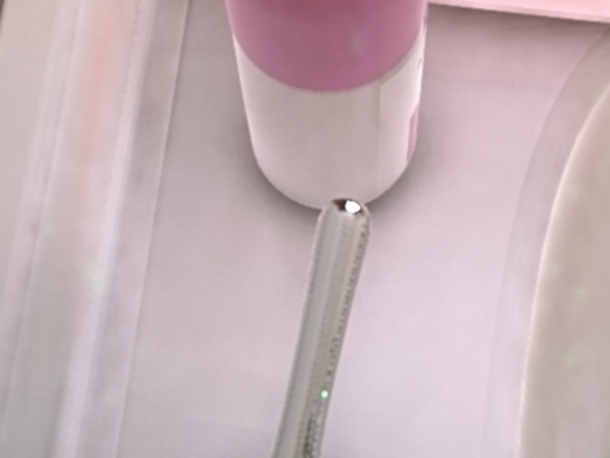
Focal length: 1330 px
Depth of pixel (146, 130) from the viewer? about 31.6 cm
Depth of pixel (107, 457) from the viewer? about 29.8 cm
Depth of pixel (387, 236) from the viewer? about 31.0 cm
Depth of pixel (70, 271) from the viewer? about 27.3 cm
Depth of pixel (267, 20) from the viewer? about 21.5 cm
